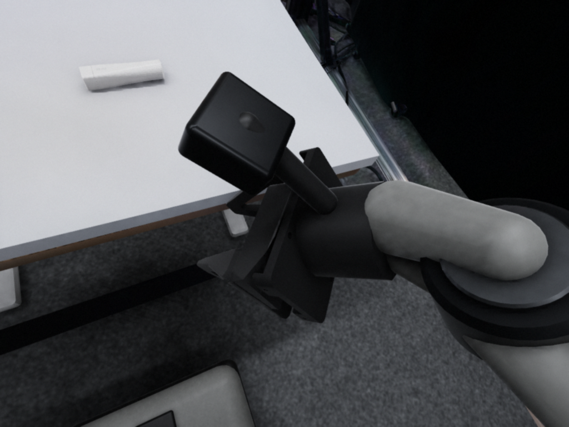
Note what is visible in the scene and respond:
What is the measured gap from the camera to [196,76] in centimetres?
39.2

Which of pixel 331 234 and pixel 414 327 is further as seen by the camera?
pixel 414 327

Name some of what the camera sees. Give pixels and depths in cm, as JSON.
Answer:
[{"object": "white tube", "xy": [96, 80], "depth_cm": 33.7}]

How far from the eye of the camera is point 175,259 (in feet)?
2.91

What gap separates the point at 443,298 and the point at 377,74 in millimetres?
1451

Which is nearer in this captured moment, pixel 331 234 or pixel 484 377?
pixel 331 234

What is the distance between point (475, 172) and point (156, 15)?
1.21m

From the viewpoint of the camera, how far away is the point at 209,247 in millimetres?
924

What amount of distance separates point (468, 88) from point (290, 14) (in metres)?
0.91

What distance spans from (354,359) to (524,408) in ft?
1.84

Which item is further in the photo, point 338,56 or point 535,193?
point 338,56

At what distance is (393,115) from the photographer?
135.9cm

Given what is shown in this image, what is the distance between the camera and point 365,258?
0.15m

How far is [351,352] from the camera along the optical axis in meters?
0.87

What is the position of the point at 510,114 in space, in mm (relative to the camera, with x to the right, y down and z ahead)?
(772, -336, 1006)

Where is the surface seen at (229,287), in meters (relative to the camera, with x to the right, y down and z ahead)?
(-0.166, 0.220, 0.882)

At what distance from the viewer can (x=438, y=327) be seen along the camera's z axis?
96.2cm

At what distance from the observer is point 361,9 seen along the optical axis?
1.39 m
